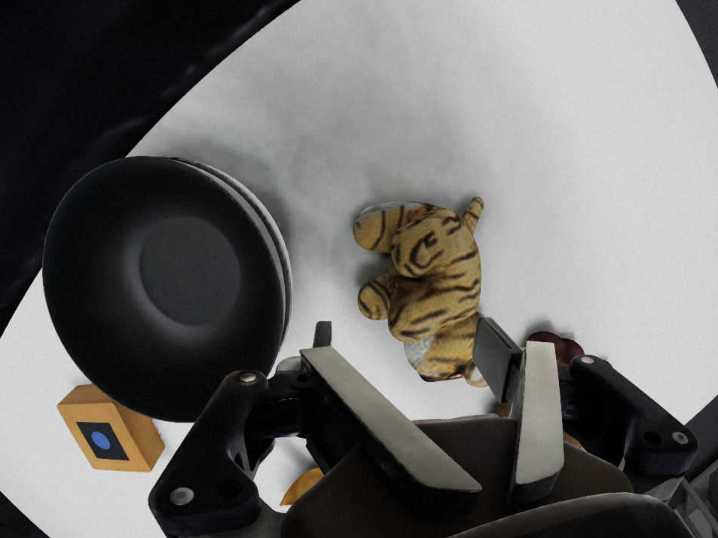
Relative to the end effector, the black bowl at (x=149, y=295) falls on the left.
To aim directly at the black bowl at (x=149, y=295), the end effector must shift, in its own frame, down.
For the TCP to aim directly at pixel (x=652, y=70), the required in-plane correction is 243 mm right and 187 mm up.
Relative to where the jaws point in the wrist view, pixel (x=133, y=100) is 136 mm up.
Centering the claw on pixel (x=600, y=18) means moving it 184 mm right and 219 mm up.
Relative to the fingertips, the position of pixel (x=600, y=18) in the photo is higher.
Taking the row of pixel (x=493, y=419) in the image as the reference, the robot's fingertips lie above it.
